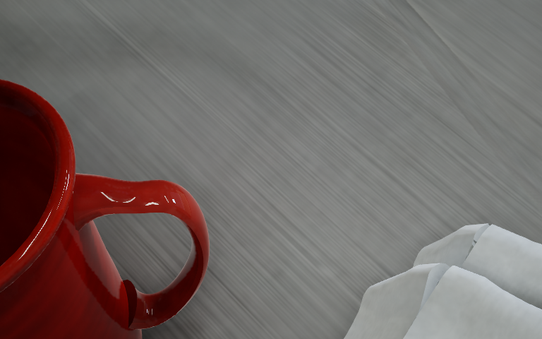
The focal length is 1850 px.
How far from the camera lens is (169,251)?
1.860ft

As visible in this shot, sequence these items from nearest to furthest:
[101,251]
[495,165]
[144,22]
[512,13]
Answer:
1. [101,251]
2. [495,165]
3. [512,13]
4. [144,22]

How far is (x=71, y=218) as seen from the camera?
490 millimetres

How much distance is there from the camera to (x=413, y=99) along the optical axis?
22.97 inches

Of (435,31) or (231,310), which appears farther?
(435,31)

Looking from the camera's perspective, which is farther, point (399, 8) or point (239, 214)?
point (399, 8)

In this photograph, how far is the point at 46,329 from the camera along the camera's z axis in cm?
48.7

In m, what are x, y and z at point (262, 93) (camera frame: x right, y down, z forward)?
(-0.003, -0.025, 0.604)

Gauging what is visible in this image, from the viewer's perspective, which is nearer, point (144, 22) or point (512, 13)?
point (512, 13)

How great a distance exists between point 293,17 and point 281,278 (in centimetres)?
11.5

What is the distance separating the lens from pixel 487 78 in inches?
22.88

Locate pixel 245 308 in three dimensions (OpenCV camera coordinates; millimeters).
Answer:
(-7, 41, 543)

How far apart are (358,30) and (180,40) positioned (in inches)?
2.50

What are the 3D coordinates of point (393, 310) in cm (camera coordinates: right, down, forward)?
(3.2, 3.7, 48.4)

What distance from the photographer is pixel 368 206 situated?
1.829 ft

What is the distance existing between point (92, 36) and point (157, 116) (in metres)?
0.054

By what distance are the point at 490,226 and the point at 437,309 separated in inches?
1.16

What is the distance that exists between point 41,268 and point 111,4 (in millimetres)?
198

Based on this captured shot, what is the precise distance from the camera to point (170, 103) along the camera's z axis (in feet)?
2.011

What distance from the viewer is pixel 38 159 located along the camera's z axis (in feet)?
1.724

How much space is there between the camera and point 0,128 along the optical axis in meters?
0.524

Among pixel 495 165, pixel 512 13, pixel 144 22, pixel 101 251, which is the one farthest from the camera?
pixel 144 22
